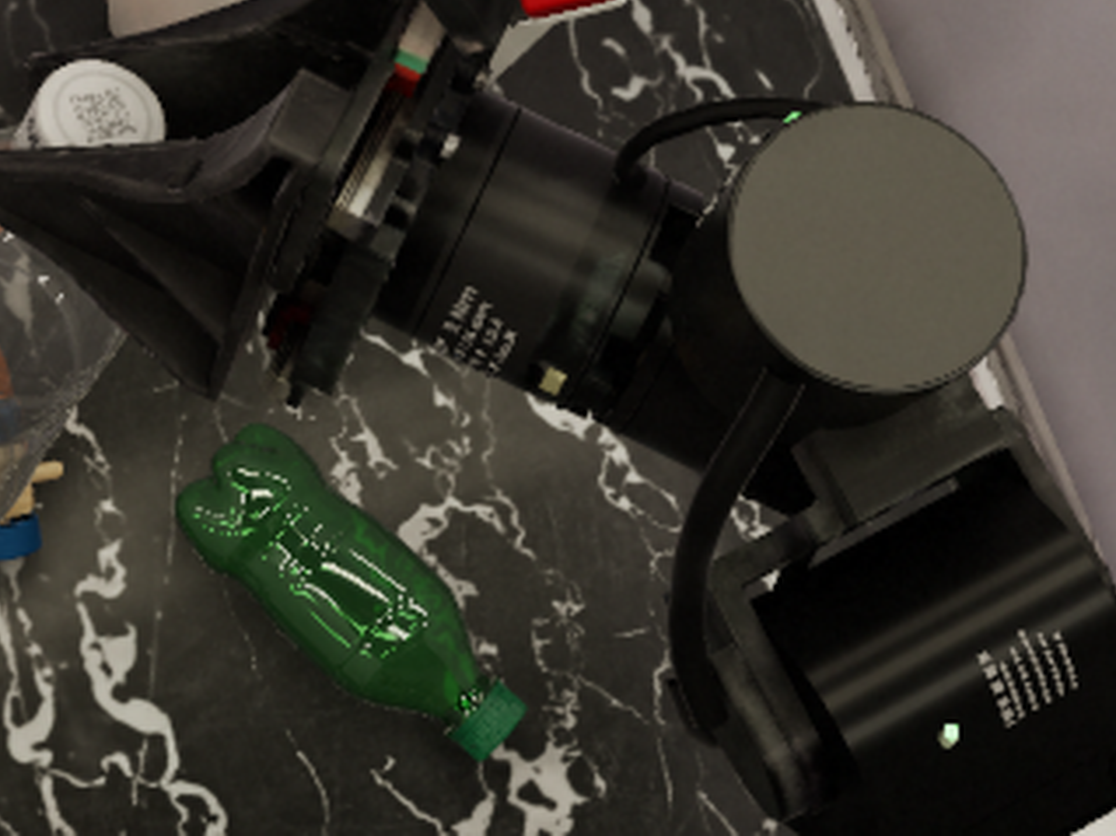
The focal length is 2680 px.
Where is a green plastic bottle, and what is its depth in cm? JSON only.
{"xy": [383, 620], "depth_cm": 105.6}
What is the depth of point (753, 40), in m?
1.21
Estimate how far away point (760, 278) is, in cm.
50.1
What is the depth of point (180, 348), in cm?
61.6
